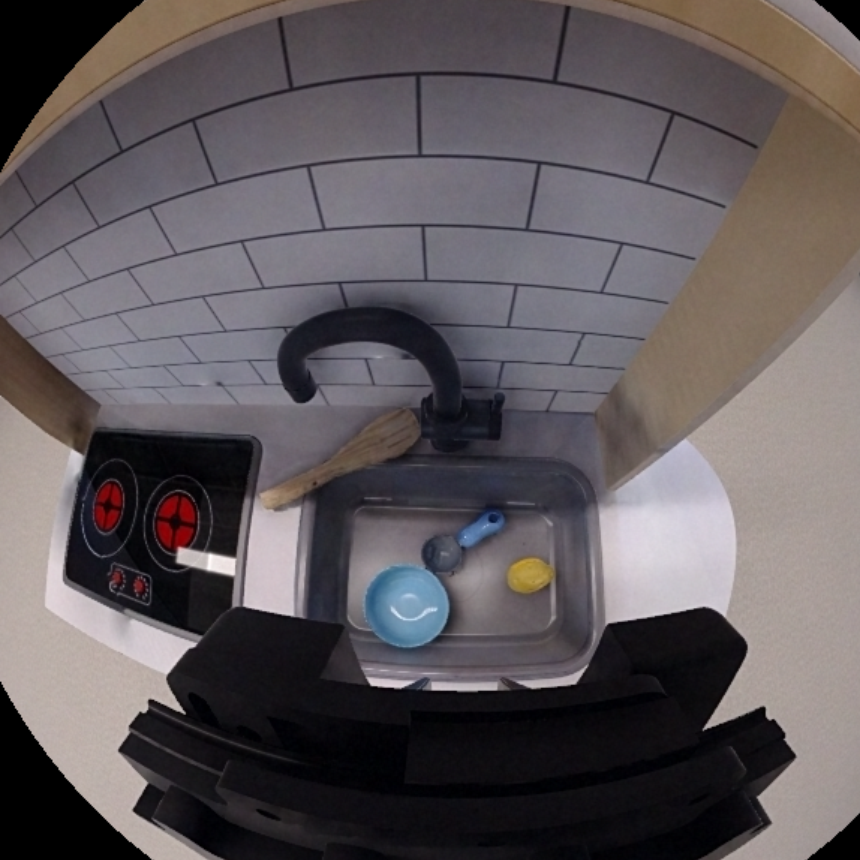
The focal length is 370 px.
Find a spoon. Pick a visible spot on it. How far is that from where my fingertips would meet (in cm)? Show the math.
Where the fingertips would meet: at (464, 685), depth ≈ 12.8 cm
Spoon: at (445, 549), depth ≈ 32.4 cm
Forward = object depth - fingertip depth = 32.4 - 12.8 = 19.6 cm
Right of the fingertips ≈ -2.4 cm
Down from the fingertips ≈ 0.4 cm
Distance = √(forward² + right² + down²) = √(19.6² + (-2.4)² + 0.4²) = 19.8 cm
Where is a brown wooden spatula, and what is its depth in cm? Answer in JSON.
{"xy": [378, 439], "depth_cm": 29.8}
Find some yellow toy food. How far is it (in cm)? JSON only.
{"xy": [540, 573], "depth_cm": 29.6}
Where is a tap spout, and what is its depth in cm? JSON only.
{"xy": [432, 343], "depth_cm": 19.8}
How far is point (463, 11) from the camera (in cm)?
6.7
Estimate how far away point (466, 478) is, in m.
0.305
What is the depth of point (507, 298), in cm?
20.2
